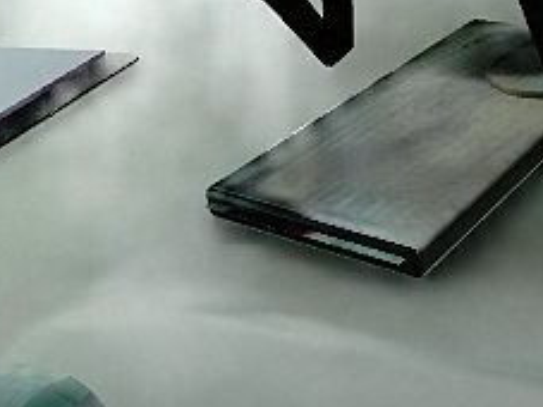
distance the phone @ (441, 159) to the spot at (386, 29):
6.1 in.
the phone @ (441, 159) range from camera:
10.8 in.
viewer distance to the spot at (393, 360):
8.5 in.
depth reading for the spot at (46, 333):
9.9 in.
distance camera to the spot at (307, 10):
12.4 in.
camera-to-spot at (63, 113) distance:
15.1 in.
